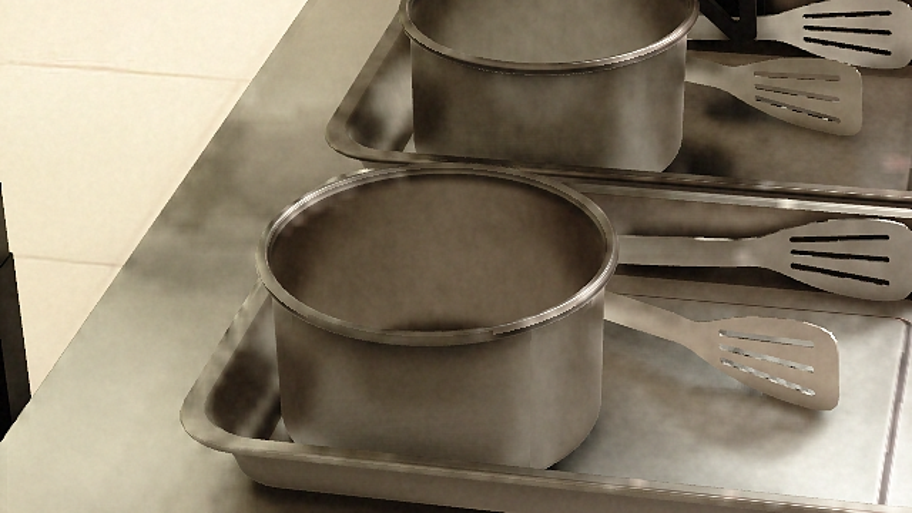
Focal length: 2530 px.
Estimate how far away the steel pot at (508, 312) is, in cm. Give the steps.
Actual size ≈ 16.1 cm
Edge pixels: (268, 291), (602, 326)
Size in the image = √((602 - 268)² + (326 - 291)²) = 336 px
Distance = focal length × actual size / size in the image = 2530 × 16.1 / 336 = 121.2 cm
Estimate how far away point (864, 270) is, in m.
1.36
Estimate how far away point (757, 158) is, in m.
1.51
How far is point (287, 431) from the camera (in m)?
1.27
